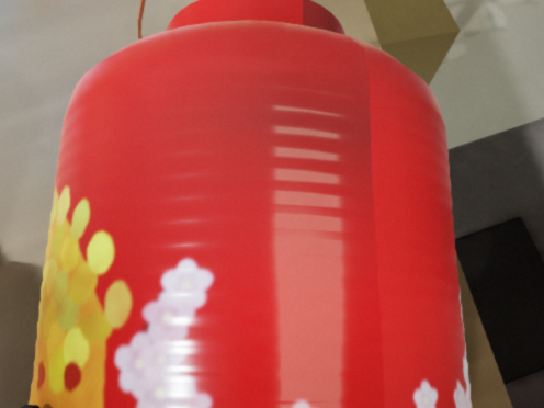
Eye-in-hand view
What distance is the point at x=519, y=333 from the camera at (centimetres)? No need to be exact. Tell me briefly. About 73 cm.
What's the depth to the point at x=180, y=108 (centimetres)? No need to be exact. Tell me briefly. 11 cm or so.
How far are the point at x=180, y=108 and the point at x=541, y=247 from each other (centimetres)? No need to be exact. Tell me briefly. Roughly 78 cm in a straight line.
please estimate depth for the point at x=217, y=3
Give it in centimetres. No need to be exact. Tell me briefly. It's roughly 15 cm from the lens.
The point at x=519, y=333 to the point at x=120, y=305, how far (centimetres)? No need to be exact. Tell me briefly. ~74 cm
